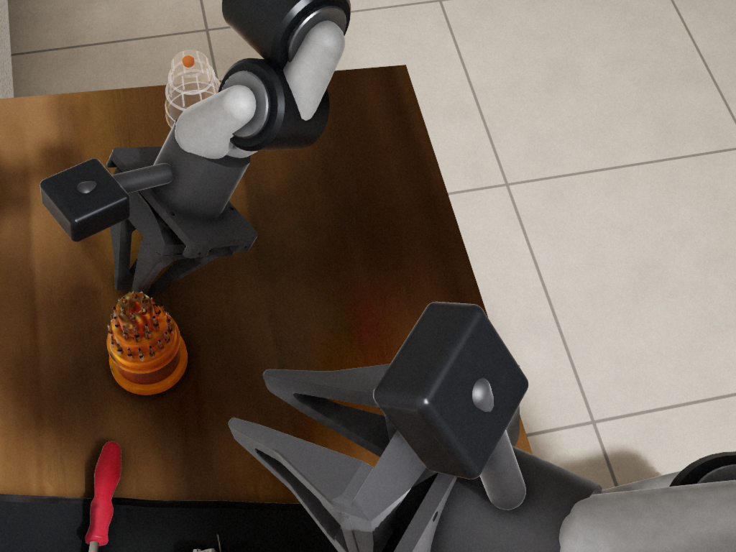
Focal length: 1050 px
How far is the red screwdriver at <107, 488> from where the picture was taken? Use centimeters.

approx. 70.5 cm

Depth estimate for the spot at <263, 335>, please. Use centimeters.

approx. 78.7 cm

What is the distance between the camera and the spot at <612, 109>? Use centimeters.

approx. 190.5 cm

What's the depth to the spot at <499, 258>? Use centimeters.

approx. 172.3 cm

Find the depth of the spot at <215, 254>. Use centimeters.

approx. 74.8 cm

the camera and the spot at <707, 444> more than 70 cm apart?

yes

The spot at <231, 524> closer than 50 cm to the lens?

no

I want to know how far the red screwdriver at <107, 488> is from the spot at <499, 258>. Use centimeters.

approx. 110.4 cm

